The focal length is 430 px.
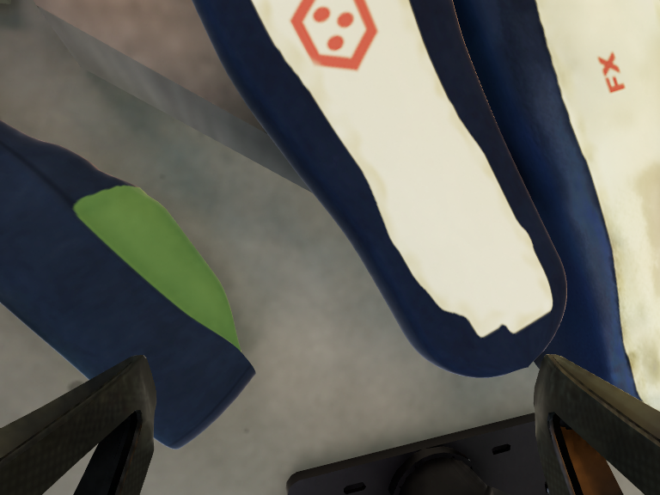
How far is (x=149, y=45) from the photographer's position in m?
0.202

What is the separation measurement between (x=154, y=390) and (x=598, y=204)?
0.534ft

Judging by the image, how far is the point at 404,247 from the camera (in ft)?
0.486

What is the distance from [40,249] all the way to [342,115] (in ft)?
0.464

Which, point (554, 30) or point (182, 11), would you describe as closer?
point (554, 30)

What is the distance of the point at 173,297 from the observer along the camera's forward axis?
0.721ft

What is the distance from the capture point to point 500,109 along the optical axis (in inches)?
6.26

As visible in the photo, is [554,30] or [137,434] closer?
[137,434]

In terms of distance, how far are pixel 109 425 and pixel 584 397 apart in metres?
0.088

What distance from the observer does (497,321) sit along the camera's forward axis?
152mm

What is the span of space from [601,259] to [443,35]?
0.336 ft

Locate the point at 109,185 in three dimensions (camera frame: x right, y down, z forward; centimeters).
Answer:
(-10.7, -3.0, 20.8)

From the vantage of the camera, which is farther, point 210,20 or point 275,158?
point 275,158

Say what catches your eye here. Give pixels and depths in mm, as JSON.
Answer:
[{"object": "navy blue shoe", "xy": [483, 250], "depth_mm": 150}]

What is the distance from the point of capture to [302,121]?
144 millimetres

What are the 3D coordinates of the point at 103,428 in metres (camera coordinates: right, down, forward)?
(-0.042, 0.034, 0.080)

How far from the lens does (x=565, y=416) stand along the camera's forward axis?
8.4cm

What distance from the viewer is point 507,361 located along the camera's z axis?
15.3 cm
